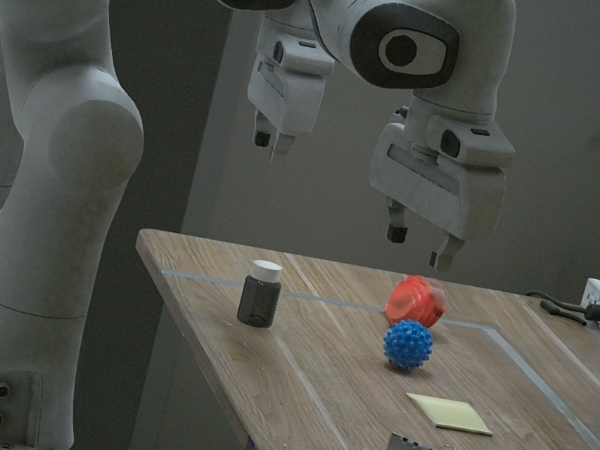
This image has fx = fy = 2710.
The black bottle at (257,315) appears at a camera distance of 3.4 metres.
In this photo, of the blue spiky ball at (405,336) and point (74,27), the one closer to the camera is point (74,27).
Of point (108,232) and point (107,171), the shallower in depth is point (107,171).
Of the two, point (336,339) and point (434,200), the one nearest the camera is point (434,200).
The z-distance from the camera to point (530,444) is 3.2 metres.
